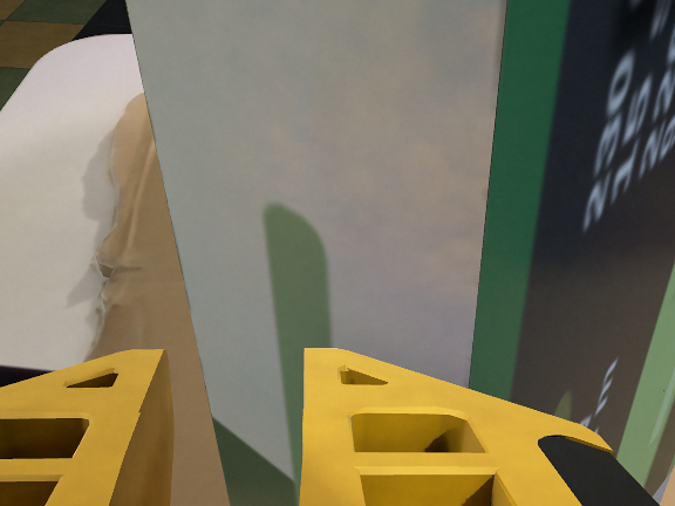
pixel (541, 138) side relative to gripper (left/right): Right
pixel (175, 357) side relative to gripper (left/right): Left
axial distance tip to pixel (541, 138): 7 millimetres
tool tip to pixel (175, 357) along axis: 278 millimetres
